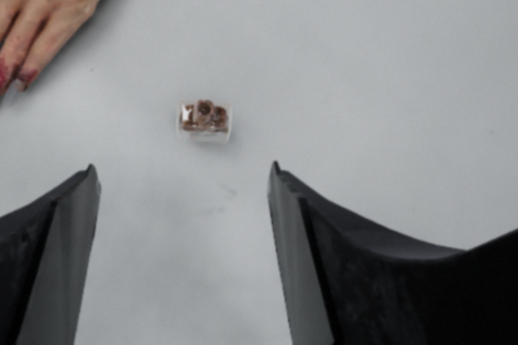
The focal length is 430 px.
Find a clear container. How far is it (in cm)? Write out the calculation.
Location: (196, 112)
Opposite edges: (175, 118), (230, 121)
Size in the image = sqrt((230 - 175)^2 + (121 - 118)^2) = 55 px
Real size ≈ 3.4 cm
Distance = focal length * real size / size in the image = 430 * 3.4 / 55 = 26.6 cm
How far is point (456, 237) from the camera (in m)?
0.287
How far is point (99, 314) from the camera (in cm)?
27.1
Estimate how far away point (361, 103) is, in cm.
30.5
